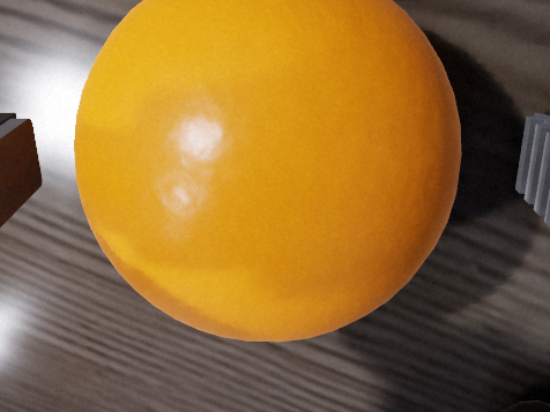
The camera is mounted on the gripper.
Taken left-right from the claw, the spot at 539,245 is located 0.051 meters right.
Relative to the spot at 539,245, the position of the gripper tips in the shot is higher.
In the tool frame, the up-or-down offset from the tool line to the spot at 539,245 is 0.024 meters down.
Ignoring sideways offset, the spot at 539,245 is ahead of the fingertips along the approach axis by 0.015 meters.
